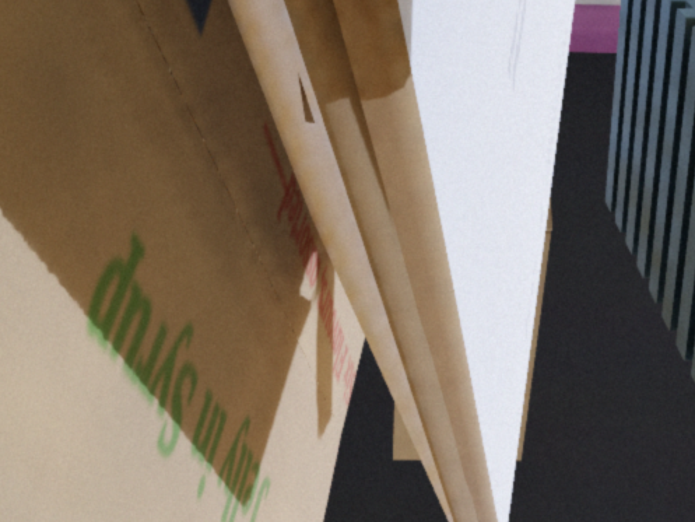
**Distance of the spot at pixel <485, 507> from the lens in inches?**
10.9 inches.

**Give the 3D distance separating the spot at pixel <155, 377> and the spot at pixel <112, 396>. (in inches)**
0.9 inches.

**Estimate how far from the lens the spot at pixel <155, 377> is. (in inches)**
10.3 inches.

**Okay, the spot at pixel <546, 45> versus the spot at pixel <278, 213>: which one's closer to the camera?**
The spot at pixel <546, 45>.

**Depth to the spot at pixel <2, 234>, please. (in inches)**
7.3 inches.

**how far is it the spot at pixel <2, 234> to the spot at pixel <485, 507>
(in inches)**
5.2 inches.

